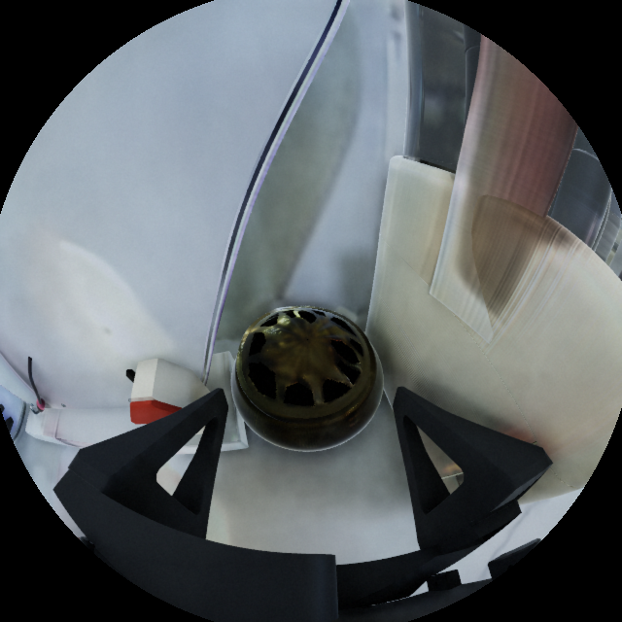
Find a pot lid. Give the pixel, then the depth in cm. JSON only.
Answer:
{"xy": [281, 354], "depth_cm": 11.1}

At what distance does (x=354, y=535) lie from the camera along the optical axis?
0.282 ft

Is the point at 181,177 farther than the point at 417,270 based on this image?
No

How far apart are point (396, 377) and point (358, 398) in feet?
0.110

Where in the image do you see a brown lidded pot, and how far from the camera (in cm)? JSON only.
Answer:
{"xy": [358, 422], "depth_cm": 10.7}

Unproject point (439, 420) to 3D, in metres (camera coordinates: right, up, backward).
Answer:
(0.044, -0.037, -0.061)

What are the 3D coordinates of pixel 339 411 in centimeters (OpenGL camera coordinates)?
(1.4, -5.0, -10.3)

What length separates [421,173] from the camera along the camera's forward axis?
7.0cm

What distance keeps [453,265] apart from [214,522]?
7.50 inches

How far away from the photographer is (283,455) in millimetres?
128

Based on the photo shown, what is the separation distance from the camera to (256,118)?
0.047 m

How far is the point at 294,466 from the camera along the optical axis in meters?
0.123

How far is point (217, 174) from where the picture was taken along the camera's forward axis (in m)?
0.055

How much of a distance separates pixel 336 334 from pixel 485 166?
106mm

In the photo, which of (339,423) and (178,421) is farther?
(339,423)

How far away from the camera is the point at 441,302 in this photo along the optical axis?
0.074 metres

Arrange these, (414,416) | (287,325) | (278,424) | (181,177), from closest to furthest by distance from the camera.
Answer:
1. (181,177)
2. (414,416)
3. (278,424)
4. (287,325)

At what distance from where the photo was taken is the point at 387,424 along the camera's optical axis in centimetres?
14.1

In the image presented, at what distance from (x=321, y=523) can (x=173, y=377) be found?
123 millimetres
